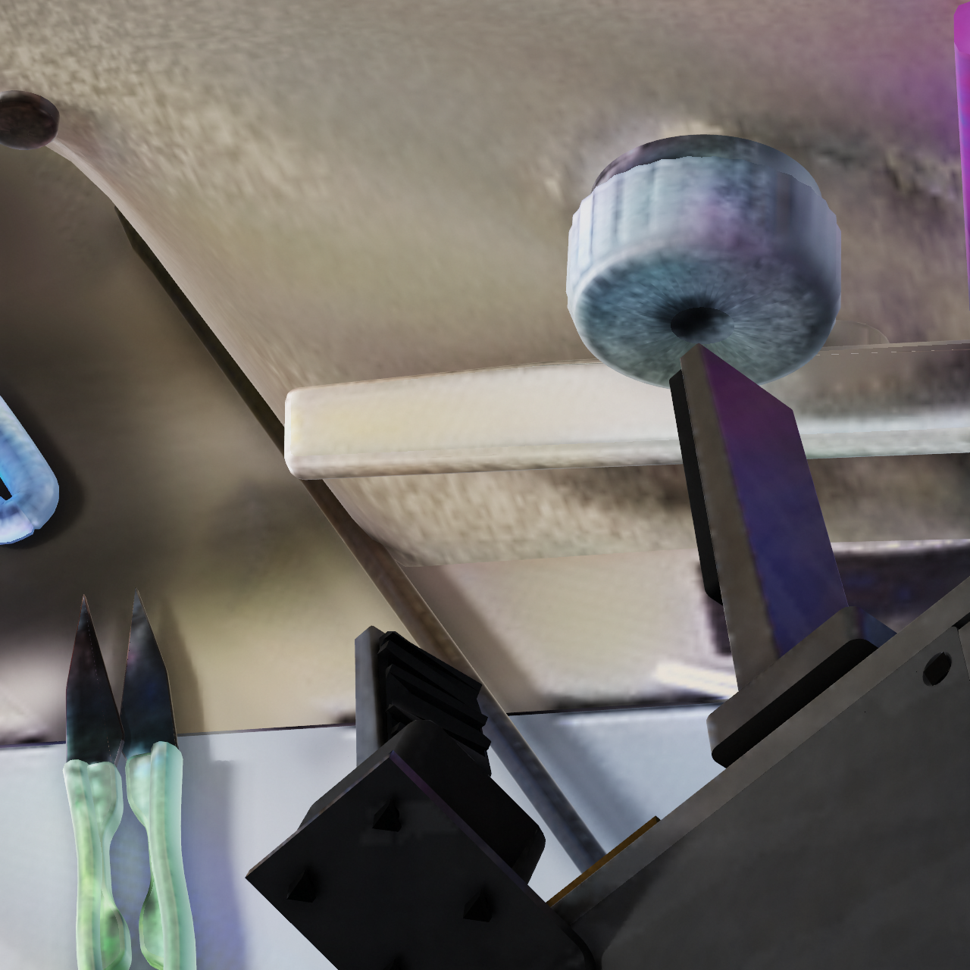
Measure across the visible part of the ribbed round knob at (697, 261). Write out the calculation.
Physical size: about 4.2 cm
Endpoints: (567, 261), (840, 261)
Apparent size = 840 - 567 = 273 px
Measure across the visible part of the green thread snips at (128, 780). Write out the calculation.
Physical size: about 2.1 cm
Endpoints: (66, 785), (182, 777)
Apparent size = sqrt((182 - 66)^2 + (785 - 777)^2) = 116 px
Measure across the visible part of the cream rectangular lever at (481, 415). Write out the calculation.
Physical size: about 1.8 cm
Endpoints: (479, 368), (484, 472)
Apparent size = sqrt((484 - 479)^2 + (472 - 368)^2) = 104 px
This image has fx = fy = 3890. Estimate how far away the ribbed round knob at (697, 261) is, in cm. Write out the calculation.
Distance from the camera = focal length * physical size / apparent size = 3890 * 4.2 / 273 = 59.8 cm
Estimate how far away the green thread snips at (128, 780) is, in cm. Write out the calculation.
Distance from the camera = focal length * physical size / apparent size = 3890 * 2.1 / 116 = 70.4 cm
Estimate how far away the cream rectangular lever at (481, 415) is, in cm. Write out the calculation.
Distance from the camera = focal length * physical size / apparent size = 3890 * 1.8 / 104 = 67.3 cm
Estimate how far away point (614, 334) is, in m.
0.611
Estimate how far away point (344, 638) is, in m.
0.714
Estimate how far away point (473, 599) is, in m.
0.713
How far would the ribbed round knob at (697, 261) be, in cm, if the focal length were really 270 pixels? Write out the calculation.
Distance from the camera = focal length * physical size / apparent size = 270 * 4.2 / 273 = 4.2 cm
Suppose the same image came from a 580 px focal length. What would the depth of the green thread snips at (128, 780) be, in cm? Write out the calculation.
Distance from the camera = focal length * physical size / apparent size = 580 * 2.1 / 116 = 10.5 cm
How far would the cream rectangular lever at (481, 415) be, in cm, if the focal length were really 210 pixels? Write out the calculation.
Distance from the camera = focal length * physical size / apparent size = 210 * 1.8 / 104 = 3.6 cm
